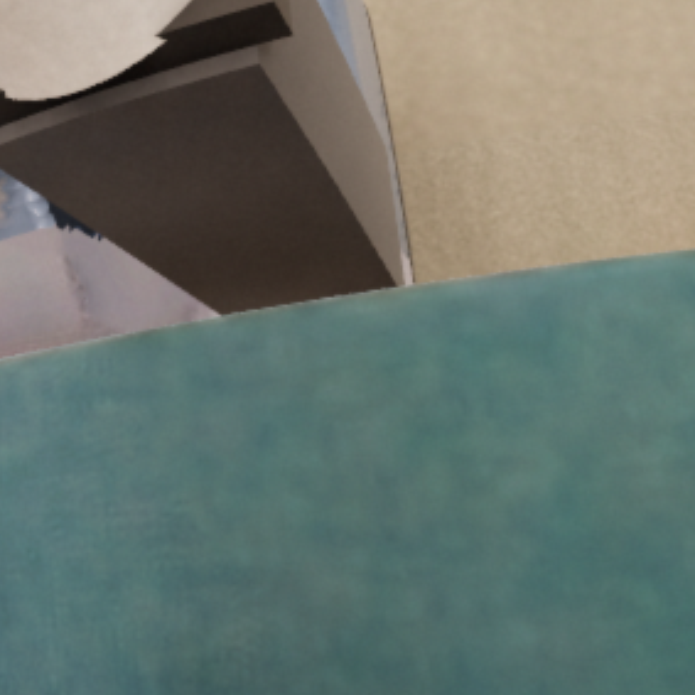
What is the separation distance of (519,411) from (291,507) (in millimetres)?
80

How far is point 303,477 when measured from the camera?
253 mm

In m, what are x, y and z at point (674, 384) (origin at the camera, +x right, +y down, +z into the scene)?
(0.103, 0.010, 0.232)

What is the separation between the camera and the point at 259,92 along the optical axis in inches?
12.47

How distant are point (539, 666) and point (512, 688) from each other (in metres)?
0.011

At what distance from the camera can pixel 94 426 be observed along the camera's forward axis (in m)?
0.275

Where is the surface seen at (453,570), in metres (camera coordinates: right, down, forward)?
(0.034, 0.068, 0.235)

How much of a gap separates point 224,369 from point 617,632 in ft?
0.512

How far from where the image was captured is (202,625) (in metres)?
0.249

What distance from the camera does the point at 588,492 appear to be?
23.1 cm

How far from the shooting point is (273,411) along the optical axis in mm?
260

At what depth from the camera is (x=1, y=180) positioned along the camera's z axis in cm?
48.1

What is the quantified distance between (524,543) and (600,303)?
0.079 metres

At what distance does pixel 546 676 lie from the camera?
0.220m

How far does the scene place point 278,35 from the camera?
29.5 cm

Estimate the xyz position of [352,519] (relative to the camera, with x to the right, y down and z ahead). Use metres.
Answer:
(0.002, 0.055, 0.246)
